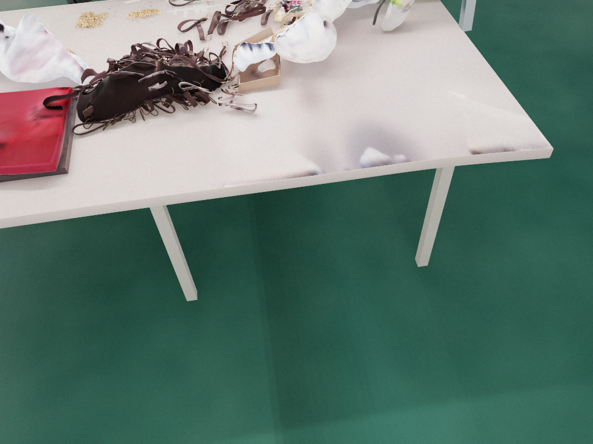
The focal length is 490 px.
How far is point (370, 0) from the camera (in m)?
2.036
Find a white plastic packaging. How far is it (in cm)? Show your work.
Position in the image: (248, 51)
Edges: (233, 61), (271, 42)
Size in pixels = √((271 - 233)² + (61 - 42)²) = 42 px
True size ≈ 15.4 cm
Distance = focal length · true size / size in pixels = 490 · 15.4 / 42 = 179.7 cm
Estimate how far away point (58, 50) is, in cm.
173.3
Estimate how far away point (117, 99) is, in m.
1.604
